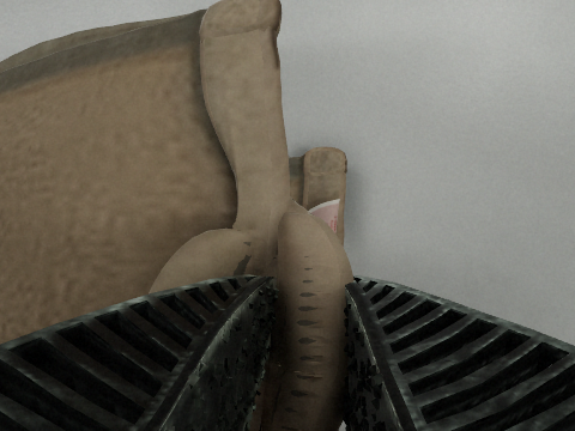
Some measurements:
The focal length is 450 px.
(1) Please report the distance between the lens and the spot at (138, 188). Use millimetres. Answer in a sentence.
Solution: Along the camera's viewing axis, the spot at (138, 188) is 91 mm out.
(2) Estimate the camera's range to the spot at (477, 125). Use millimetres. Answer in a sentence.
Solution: The z-distance from the camera to the spot at (477, 125) is 187 mm.
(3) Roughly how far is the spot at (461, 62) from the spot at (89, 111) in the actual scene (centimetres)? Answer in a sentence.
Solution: Measured in 3D, the distance from the spot at (461, 62) to the spot at (89, 111) is 16.0 cm.
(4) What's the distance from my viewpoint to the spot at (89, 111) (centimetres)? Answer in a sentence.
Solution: From the viewpoint of this photo, the spot at (89, 111) is 10.0 cm away.
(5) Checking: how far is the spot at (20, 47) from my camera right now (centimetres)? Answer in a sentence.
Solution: From the lens, the spot at (20, 47) is about 20.9 cm away.
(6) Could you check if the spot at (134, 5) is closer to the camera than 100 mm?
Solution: nope
